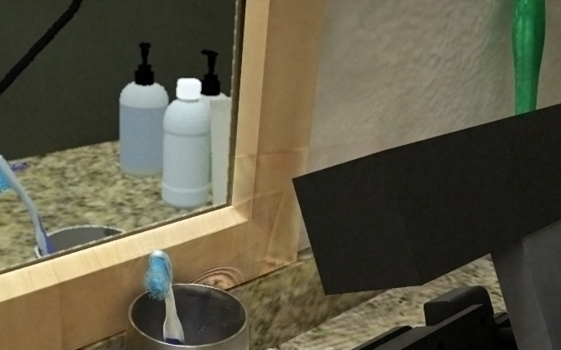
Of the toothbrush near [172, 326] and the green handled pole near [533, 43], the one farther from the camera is the green handled pole.
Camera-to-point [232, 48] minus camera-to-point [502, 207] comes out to 13.9 in.
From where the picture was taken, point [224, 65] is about 19.7 in away.
